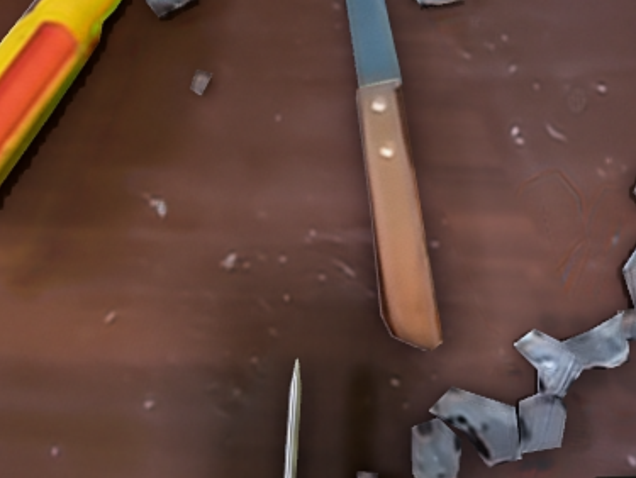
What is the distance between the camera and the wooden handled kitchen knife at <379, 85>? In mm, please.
217
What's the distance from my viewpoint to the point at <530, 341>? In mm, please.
196
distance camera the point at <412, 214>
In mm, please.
204
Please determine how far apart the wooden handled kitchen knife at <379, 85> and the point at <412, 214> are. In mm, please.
58
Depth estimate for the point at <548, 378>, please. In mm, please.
191
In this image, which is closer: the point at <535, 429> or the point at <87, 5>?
point at <535, 429>
